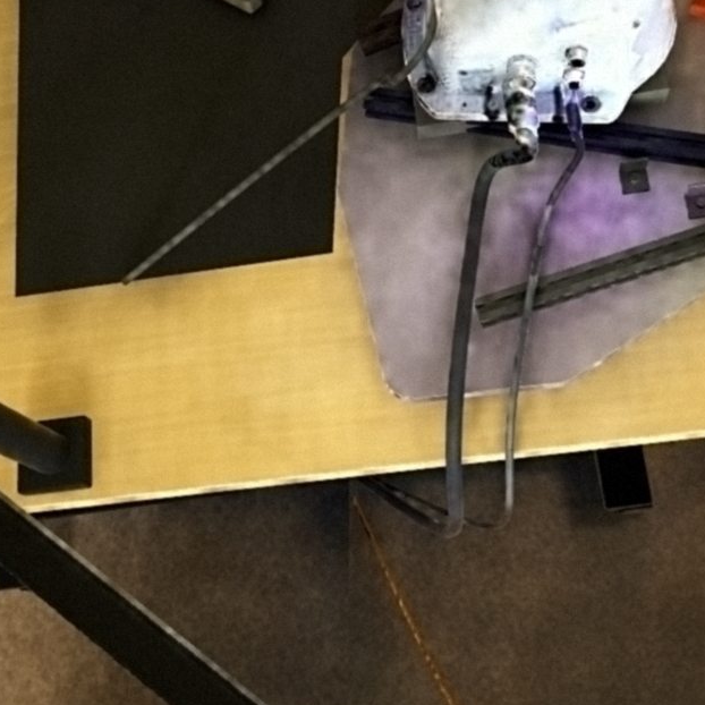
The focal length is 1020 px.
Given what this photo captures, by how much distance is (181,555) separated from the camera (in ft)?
5.150

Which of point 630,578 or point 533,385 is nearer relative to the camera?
point 533,385

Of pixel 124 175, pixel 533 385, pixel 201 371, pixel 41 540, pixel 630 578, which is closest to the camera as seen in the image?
pixel 41 540

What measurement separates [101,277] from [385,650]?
82.3 cm

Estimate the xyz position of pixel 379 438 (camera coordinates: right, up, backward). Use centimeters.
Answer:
(2.1, -6.9, -81.5)

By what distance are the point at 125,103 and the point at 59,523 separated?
87.7 cm

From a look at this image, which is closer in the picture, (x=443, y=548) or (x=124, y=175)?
(x=124, y=175)

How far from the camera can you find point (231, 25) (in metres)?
0.951

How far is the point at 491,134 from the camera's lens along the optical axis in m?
0.864

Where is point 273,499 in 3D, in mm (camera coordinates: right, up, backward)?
(-122, -228, -1576)

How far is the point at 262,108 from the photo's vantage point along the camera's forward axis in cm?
92.0

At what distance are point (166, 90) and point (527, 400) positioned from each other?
440mm

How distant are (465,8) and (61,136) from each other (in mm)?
398

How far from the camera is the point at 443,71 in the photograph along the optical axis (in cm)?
81.2

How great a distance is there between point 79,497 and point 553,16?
52.8 centimetres

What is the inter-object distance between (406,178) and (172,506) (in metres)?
0.890

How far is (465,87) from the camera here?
824 mm

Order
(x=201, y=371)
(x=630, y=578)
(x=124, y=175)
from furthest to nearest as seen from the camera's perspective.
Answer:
(x=630, y=578) → (x=124, y=175) → (x=201, y=371)

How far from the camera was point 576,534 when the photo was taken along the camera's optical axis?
58.93 inches

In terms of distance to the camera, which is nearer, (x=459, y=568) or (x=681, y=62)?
(x=681, y=62)

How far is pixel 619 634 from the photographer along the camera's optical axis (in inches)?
56.98

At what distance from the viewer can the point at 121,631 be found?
0.389 m

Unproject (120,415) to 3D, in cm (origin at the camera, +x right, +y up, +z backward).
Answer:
(-19.5, -5.3, -85.1)
